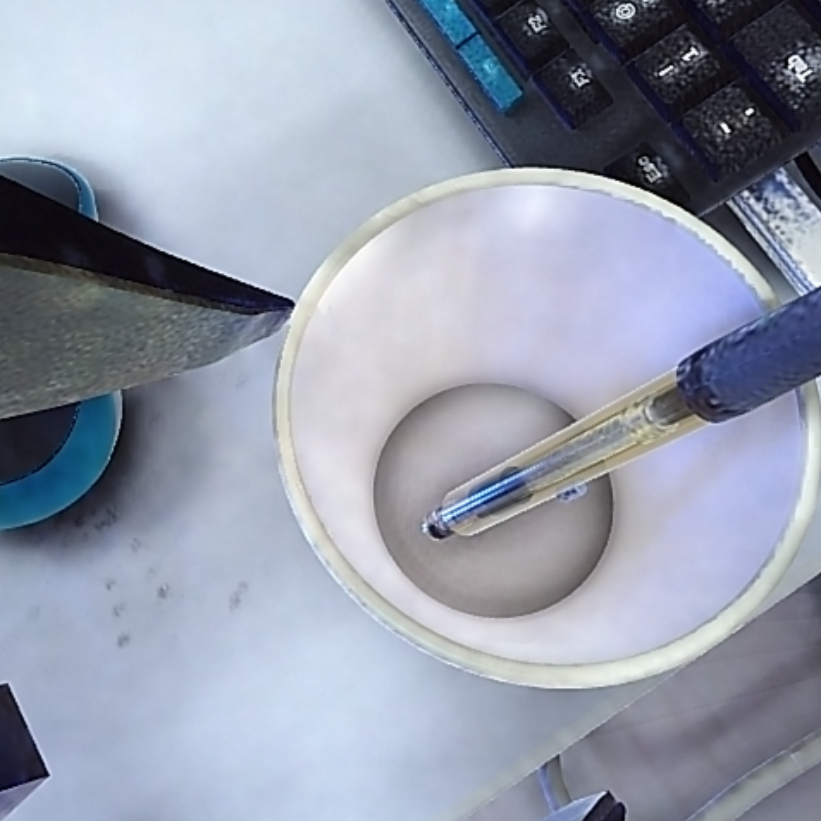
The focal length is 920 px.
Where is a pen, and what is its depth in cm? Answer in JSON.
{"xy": [799, 334], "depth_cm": 11.7}
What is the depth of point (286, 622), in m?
0.209
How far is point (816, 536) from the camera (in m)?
0.204
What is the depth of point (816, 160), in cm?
23.6
